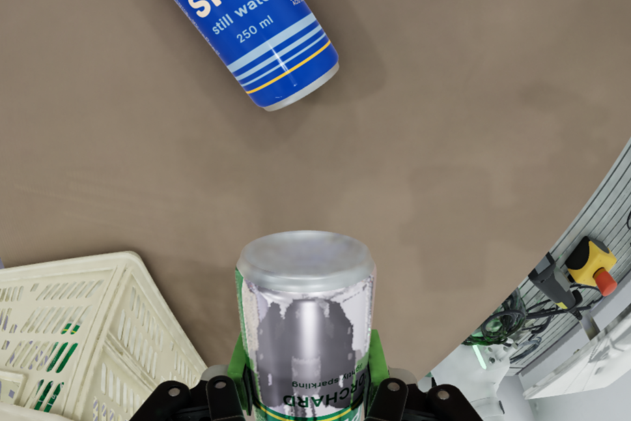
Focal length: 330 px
<question>The cream basket at pixel 131,352 — how much sideways and how much up or down to line up, in centimetres? Digits only. Positive means right and down.</question>
<answer>(-24.0, 15.5)</answer>
<question>Tell me whether the jaws would still fall short of the cream basket at pixel 131,352 once pushed 10 cm along their axis. Answer yes or no.</question>
<answer>Yes</answer>
